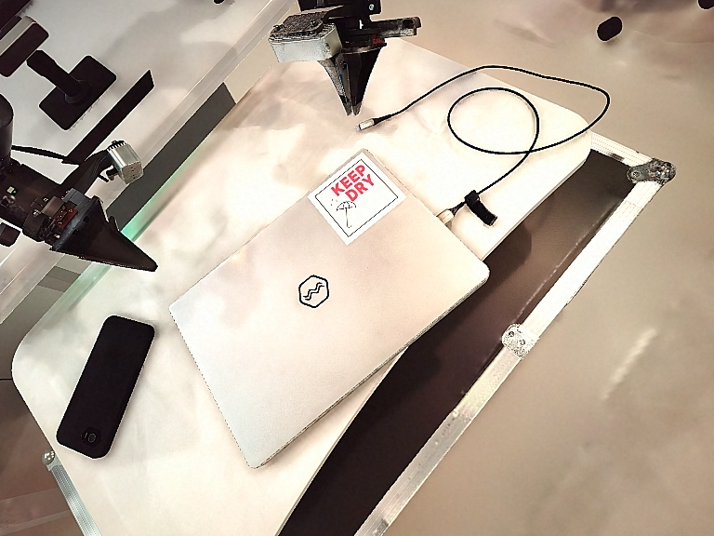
> How far is it from the black phone at (99, 400) over to the silver laptop at (339, 295), in inches?
about 13.1 inches
> Distance of the point at (276, 529) relative to the point at (281, 364), in inches?
about 6.4 inches
> Find the depth of the black phone at (99, 400). I need it in inches.
about 18.6 inches
> Compute the depth of the silver laptop at (339, 295) in camera coordinates. I need it in inches.
about 16.7 inches
> distance from camera to the point at (537, 321), in inches?
about 21.8 inches
> does the point at (253, 424) sit further than 9 inches away from the lens
Return a boolean.
true
